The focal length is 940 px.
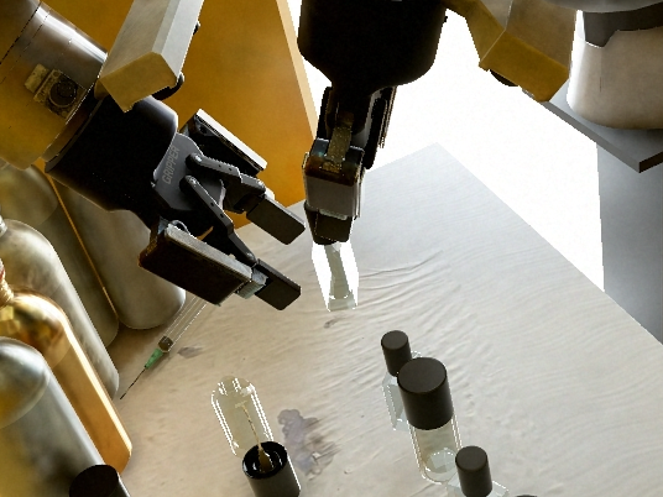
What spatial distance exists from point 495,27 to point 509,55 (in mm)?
14

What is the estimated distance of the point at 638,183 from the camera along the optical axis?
969 mm

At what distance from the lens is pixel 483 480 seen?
55.2cm

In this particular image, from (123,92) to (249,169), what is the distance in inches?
6.66

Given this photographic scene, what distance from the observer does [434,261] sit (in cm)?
81.5

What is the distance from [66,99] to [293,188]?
0.509 metres

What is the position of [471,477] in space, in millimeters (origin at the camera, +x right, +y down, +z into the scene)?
(82, 134, 548)

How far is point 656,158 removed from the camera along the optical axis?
0.844 meters

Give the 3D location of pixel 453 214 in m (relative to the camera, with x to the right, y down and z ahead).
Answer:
(0.112, -0.031, 0.861)

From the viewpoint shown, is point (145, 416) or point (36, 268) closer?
point (36, 268)

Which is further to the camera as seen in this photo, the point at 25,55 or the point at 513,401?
the point at 513,401

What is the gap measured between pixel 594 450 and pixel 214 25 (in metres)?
0.510

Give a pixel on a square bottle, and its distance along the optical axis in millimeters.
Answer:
(332, 266), 590 millimeters

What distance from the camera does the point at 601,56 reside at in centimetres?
86.0

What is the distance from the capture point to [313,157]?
481 mm

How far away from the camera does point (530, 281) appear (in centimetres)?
77.1

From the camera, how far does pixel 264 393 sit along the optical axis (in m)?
0.737

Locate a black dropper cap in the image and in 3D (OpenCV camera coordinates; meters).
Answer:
[271,477], at (-0.040, 0.153, 0.625)

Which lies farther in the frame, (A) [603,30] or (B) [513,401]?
(A) [603,30]
